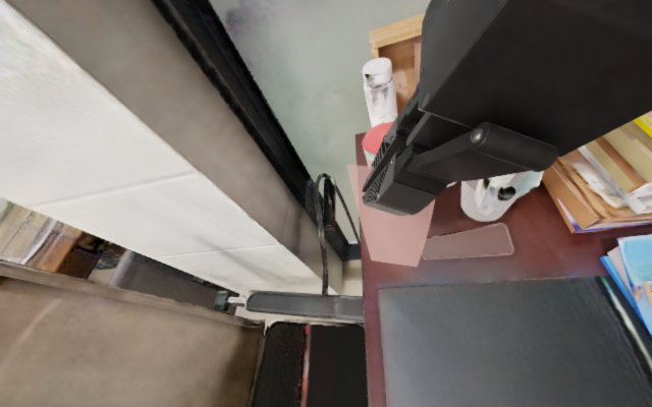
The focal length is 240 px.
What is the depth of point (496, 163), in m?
0.081
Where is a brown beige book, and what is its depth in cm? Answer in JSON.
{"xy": [625, 179], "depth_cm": 26.5}
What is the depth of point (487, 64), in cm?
6.4
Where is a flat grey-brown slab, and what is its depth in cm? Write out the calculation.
Pixel: (490, 236)
Endpoints: (466, 230), (468, 257)
Apparent size = √((468 - 466)² + (257 - 230)²) = 27 px
Actual size ≈ 4.0 cm
Distance = focal length × actual size / apparent size = 240 × 4.0 / 27 = 35.6 cm
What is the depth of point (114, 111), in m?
0.303
